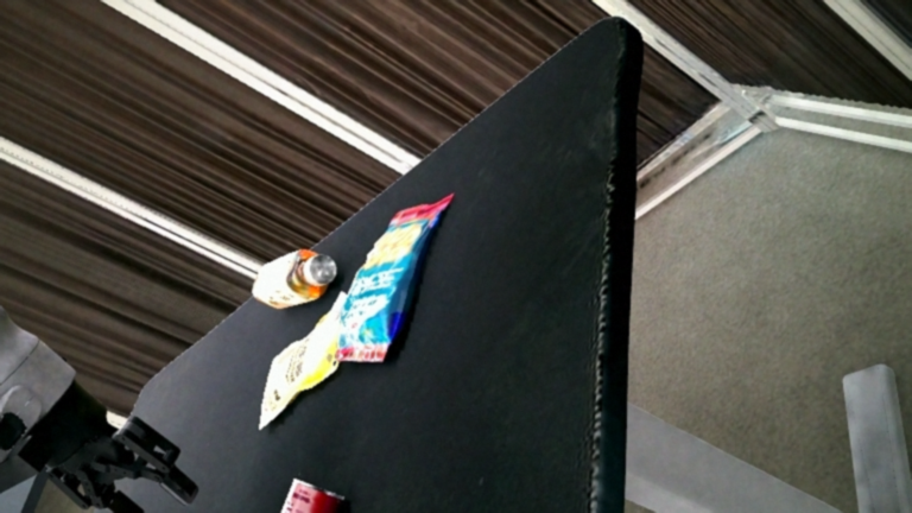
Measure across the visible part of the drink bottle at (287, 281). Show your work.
True size ~ 6.9 cm
Edges: (280, 257), (295, 304)
Size in pixels = sqrt((295 - 280)**2 + (304 - 257)**2) = 49 px
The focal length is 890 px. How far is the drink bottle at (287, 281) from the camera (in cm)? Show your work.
Depth = focal length * true size / size in pixels = 890 * 6.9 / 49 = 125.3 cm
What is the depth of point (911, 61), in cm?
109.4
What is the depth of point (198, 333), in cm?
214.5
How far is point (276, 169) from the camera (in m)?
1.91
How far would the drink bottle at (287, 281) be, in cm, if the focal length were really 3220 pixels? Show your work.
Depth = focal length * true size / size in pixels = 3220 * 6.9 / 49 = 453.4 cm
